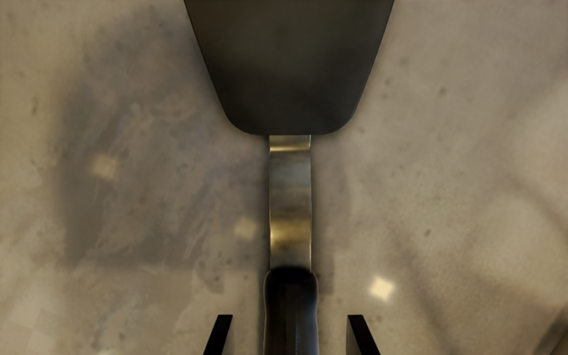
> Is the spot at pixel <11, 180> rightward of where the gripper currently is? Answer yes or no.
No.
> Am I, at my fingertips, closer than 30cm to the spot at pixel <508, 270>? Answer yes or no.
Yes.
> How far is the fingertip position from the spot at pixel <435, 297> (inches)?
3.3
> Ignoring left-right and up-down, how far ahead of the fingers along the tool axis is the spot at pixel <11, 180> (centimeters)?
2.1
